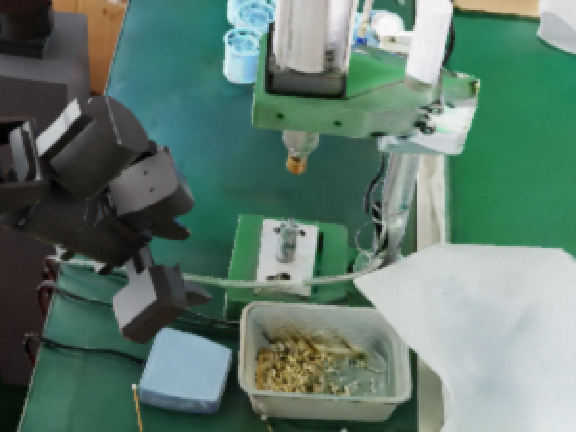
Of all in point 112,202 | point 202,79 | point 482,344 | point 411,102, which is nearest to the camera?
point 112,202

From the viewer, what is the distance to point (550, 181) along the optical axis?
1506 millimetres

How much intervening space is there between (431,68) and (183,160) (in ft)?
1.544

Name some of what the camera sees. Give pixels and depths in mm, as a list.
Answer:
- white foam sheet [525, 342]: 1211 mm

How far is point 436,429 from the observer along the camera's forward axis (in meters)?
1.235

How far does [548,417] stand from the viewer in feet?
3.760

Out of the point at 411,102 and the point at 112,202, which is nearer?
the point at 112,202

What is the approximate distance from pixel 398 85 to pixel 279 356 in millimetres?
339

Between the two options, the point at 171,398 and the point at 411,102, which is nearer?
the point at 411,102

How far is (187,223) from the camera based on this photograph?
1.399 metres

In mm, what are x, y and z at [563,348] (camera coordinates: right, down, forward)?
(285, 137, 1213)

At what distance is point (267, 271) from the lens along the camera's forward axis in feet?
4.232

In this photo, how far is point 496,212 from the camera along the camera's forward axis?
146.1 centimetres

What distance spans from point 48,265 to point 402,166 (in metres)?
0.428

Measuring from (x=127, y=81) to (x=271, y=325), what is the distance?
449 mm

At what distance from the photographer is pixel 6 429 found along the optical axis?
2.012m

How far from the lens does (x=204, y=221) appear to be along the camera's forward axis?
4.605 feet

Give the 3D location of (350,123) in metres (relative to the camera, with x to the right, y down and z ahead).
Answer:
(0.057, -0.084, 1.090)
